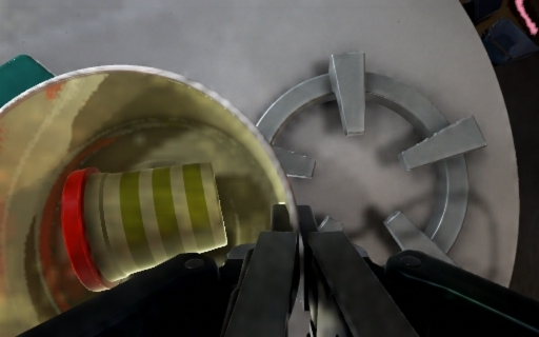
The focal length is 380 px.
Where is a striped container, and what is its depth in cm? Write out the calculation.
Position in the image: (182, 216)
Edges: (86, 231), (219, 204)
Size in pixels = sqrt((219 - 86)^2 + (231 - 204)^2) = 136 px
True size: about 4.8 cm
Distance from the camera = focal length * true size / size in pixels = 380 * 4.8 / 136 = 13.4 cm
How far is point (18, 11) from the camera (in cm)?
23.7
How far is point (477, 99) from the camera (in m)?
0.231
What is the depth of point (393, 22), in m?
0.236
